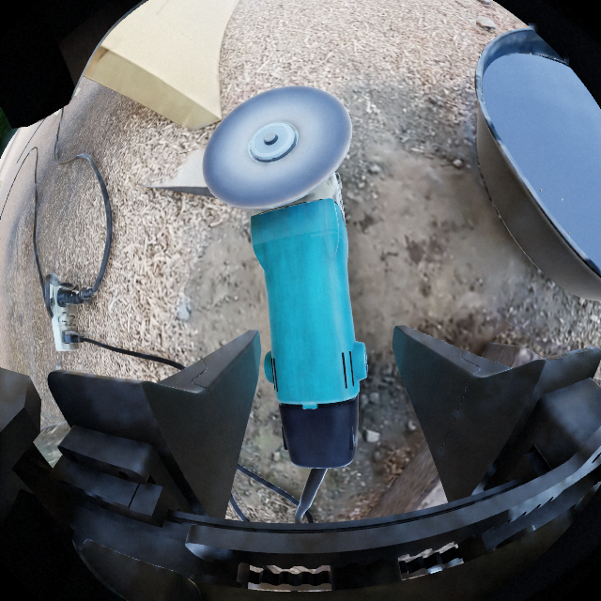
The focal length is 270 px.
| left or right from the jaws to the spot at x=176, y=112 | Left. |
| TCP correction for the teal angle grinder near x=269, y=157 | Left by 0.03 m; up by 0.08 m. |
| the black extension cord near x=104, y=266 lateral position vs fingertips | Left by 0.25 m. |
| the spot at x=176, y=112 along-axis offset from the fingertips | 0.18 m. |
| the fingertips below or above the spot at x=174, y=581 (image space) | Above. |
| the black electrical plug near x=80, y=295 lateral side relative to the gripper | Left. |
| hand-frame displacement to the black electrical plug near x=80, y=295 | Left by 0.31 m; down by 0.04 m; forward by 0.17 m. |
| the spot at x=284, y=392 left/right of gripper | Left. |
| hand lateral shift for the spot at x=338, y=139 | Right by 0.01 m. |
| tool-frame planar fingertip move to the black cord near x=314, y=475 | Left by 0.00 m; down by 0.12 m. |
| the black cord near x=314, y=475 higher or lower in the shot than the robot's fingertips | Lower. |
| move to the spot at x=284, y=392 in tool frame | Left by 0.02 m; down by 0.06 m; forward by 0.03 m. |
